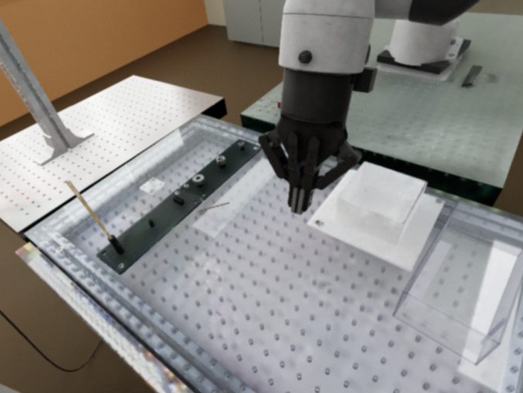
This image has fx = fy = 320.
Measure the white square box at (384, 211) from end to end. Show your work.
Actual size ≈ 17.5 cm
Opposite edges: (334, 188), (430, 232)
Size in pixels = √((430 − 334)² + (232 − 188)²) = 106 px
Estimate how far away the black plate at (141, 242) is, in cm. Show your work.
Actual size ≈ 19.8 cm
Opposite edges: (105, 263), (186, 192)
Size in pixels = √((186 − 105)² + (263 − 192)²) = 108 px
Depth = focal length × actual size ÷ size in pixels = 320 × 19.8 ÷ 108 = 58.7 cm
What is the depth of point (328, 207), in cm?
57.2
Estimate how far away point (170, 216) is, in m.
0.597
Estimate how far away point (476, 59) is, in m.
0.862
